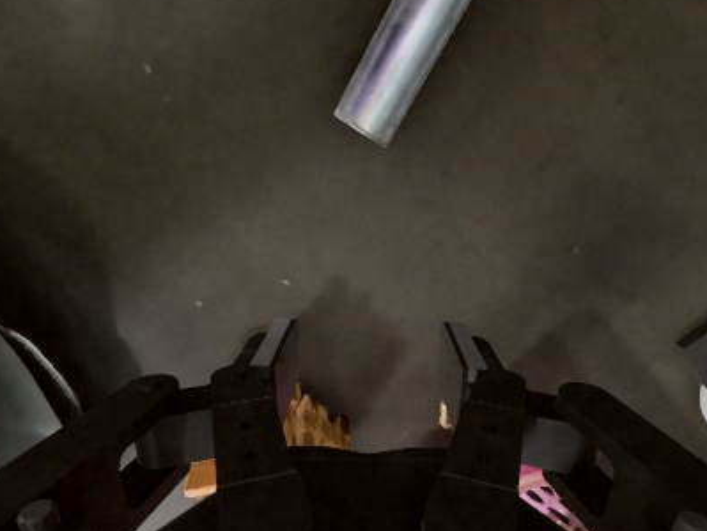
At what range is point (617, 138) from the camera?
273 millimetres

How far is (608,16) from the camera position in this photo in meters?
0.252

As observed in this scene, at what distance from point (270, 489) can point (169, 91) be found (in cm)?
22.6

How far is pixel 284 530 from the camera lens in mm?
56

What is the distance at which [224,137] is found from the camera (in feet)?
0.830

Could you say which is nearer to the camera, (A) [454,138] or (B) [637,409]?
(A) [454,138]

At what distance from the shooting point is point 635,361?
1.086 ft

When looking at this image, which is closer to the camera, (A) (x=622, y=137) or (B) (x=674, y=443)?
(B) (x=674, y=443)

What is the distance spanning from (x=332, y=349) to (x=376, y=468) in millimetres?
223

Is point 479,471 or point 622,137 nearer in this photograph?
point 479,471

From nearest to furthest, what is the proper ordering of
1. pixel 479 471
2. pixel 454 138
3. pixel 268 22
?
1. pixel 479 471
2. pixel 268 22
3. pixel 454 138

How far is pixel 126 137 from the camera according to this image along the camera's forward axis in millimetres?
249

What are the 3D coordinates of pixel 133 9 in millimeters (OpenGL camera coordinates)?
(-97, 112, -232)

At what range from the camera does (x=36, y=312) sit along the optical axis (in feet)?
0.898

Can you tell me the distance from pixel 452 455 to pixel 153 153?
0.230 metres

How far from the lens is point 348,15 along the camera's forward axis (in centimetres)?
24.1

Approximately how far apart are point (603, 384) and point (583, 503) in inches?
11.03

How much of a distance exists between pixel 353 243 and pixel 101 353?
0.167m

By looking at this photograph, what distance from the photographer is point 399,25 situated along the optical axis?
21.9 cm

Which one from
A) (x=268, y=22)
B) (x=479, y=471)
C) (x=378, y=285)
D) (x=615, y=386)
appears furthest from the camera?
(x=615, y=386)

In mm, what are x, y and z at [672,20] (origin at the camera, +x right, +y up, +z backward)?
(166, 125, -255)

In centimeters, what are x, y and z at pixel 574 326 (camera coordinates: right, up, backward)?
(15.4, -4.4, -31.5)

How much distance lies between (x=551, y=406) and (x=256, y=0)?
8.64 inches
